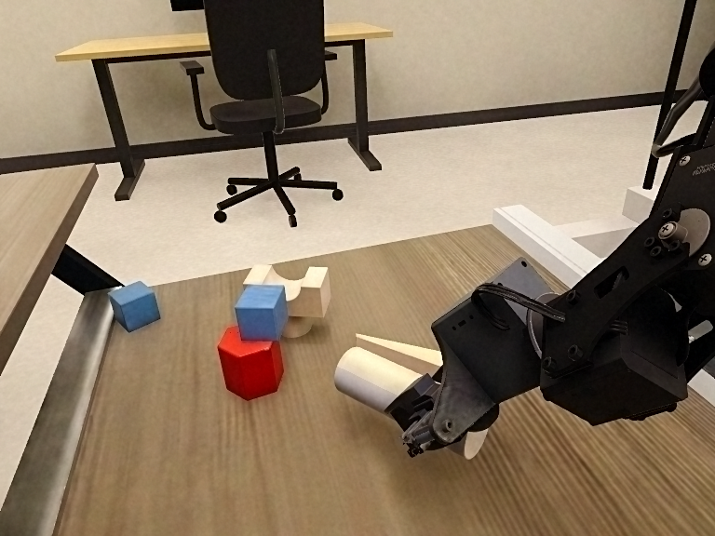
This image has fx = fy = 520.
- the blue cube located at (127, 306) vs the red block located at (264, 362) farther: the blue cube
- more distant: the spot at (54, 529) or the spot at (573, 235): the spot at (573, 235)
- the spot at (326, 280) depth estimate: 40.9 centimetres
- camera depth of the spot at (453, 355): 23.8 centimetres
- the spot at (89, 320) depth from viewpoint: 46.0 centimetres
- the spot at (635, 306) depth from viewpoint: 18.0 centimetres
